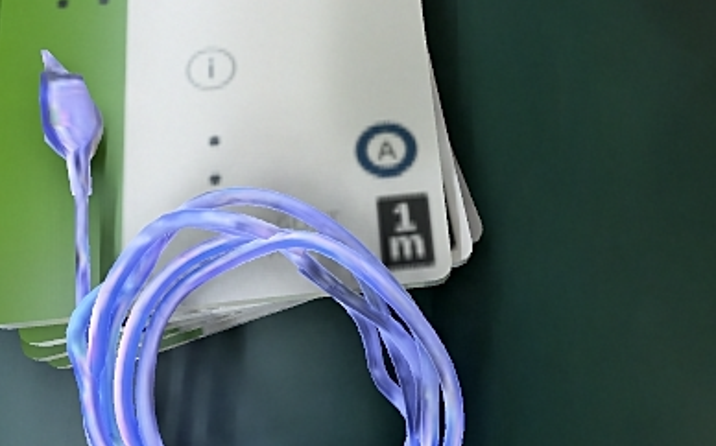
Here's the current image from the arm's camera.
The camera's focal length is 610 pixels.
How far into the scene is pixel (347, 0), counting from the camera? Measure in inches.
6.2 inches
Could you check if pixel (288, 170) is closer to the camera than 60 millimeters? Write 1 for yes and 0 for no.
0
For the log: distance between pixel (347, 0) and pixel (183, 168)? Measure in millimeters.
58 millimeters
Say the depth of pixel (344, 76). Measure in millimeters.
150 millimeters
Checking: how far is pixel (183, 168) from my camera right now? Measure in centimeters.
14.7 centimeters
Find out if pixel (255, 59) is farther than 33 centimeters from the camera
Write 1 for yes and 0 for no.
0
